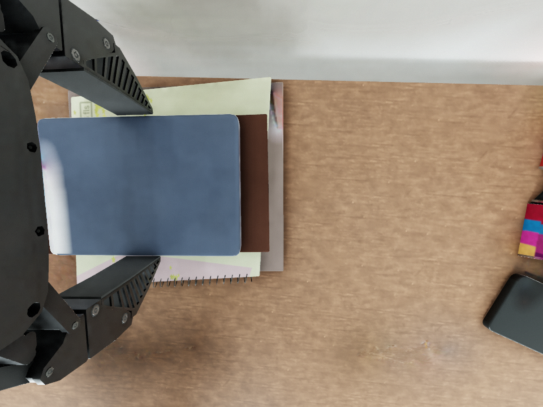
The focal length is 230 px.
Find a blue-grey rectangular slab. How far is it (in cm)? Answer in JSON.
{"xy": [177, 184], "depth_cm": 16.7}
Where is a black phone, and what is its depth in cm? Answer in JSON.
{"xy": [509, 317], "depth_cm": 25.0}
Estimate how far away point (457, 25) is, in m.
0.19
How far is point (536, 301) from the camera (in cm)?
24.7
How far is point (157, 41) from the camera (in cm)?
23.8
